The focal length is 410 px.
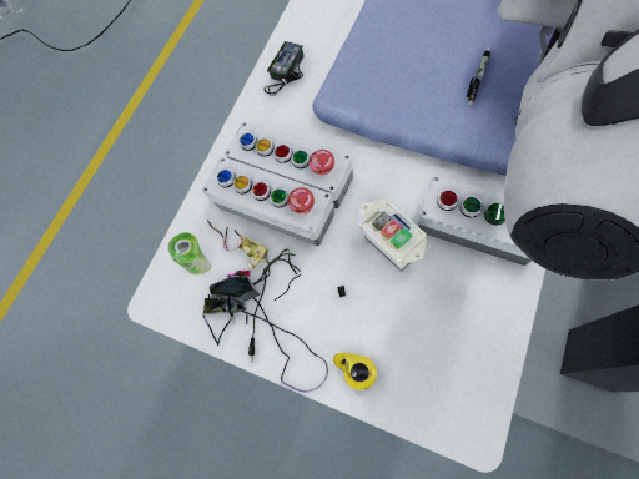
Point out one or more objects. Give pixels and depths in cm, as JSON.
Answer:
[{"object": "cream switch box", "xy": [396, 226], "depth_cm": 57.3}, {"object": "black power adapter", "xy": [222, 288], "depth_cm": 62.6}, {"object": "small yellow tape measure", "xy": [365, 373], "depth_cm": 56.2}, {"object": "black digital meter", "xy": [278, 66], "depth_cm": 77.6}, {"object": "grey button box", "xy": [287, 154], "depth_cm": 64.2}]

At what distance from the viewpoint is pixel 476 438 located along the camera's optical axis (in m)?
0.530

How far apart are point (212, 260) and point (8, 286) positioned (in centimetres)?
145.7

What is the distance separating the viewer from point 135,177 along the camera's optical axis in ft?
5.702

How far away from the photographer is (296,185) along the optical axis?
633mm

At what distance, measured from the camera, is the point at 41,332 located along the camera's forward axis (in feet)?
5.072

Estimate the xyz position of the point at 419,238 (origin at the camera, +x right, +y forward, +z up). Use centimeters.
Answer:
(14.0, 56.3, 0.1)

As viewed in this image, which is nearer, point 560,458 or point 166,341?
point 560,458

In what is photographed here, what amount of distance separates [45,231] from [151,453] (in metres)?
1.028

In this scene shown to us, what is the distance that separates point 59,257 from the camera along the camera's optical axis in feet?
5.426

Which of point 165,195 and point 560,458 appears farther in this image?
point 165,195

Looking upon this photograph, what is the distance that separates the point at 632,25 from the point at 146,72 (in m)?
2.085

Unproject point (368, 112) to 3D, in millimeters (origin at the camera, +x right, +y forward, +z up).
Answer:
(83, 685, 214)

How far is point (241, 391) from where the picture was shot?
1354 mm

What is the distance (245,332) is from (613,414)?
3.773 feet

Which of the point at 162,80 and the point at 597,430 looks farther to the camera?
the point at 162,80

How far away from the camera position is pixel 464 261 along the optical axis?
0.615m

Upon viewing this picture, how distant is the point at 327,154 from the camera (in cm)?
61.7
